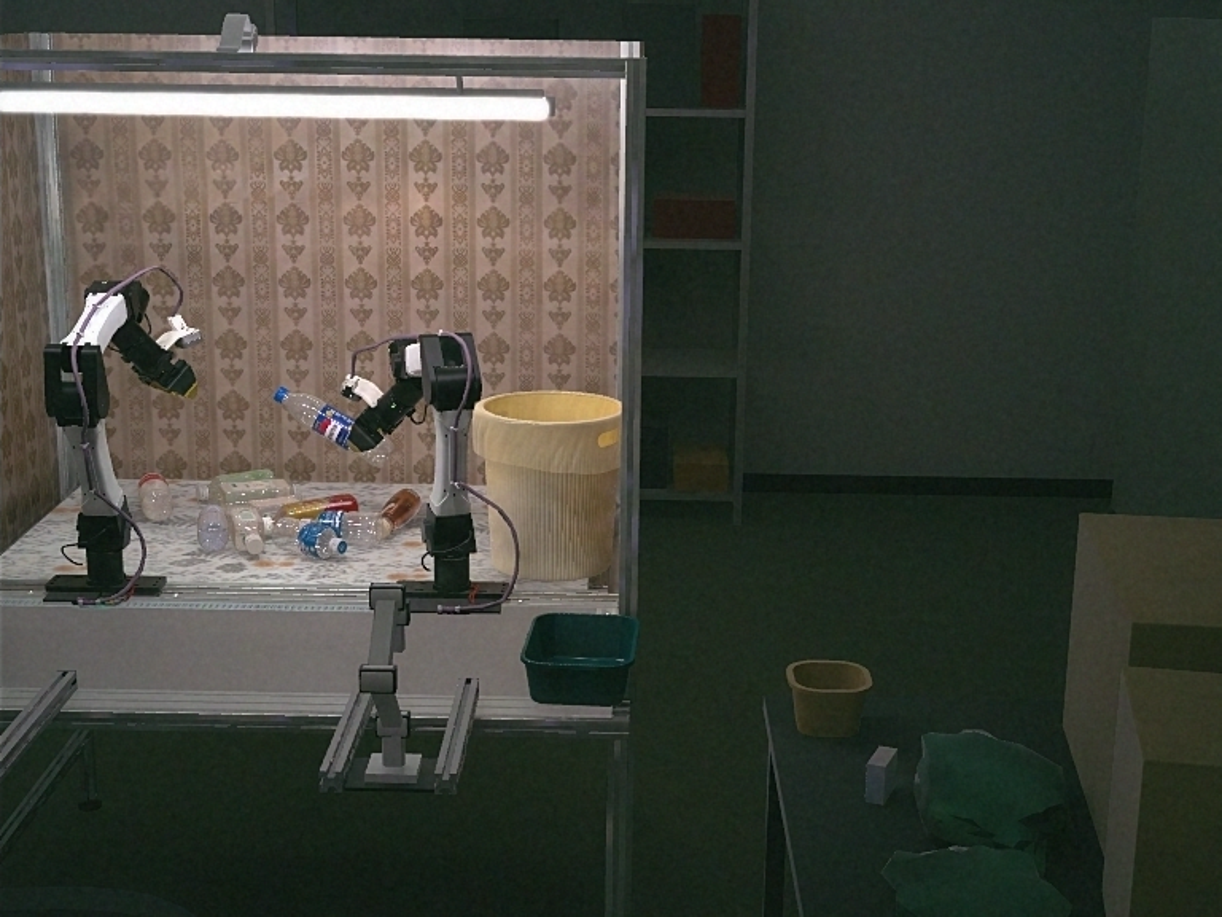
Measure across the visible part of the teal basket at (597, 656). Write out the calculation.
True size ≈ 17.0 cm
Opposite edges: (520, 657), (634, 661)
Size in the image = √((634 − 520)² + (661 − 657)²) = 114 px
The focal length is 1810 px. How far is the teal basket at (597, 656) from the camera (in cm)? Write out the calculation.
Depth = focal length × true size / size in the image = 1810 × 17.0 / 114 = 269.9 cm
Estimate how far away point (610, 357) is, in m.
3.878
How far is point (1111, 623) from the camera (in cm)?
229.1
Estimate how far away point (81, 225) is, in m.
3.820
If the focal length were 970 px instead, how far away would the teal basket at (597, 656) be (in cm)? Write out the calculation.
Depth = focal length × true size / size in the image = 970 × 17.0 / 114 = 144.6 cm
